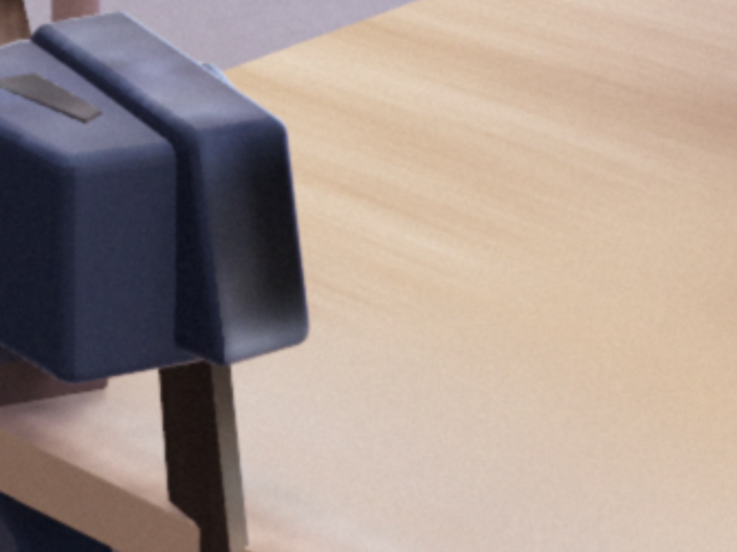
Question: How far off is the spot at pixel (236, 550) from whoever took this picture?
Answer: The camera is 44.3 cm from the spot at pixel (236, 550).

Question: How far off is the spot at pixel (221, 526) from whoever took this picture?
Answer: The camera is 44.2 cm from the spot at pixel (221, 526).

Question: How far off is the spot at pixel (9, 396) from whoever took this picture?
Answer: The camera is 48.1 cm from the spot at pixel (9, 396).

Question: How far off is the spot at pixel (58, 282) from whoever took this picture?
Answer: The camera is 41.4 cm from the spot at pixel (58, 282).

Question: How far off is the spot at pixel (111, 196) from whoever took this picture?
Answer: The camera is 41.1 cm from the spot at pixel (111, 196).

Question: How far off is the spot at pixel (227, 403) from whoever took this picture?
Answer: The camera is 43.7 cm from the spot at pixel (227, 403).

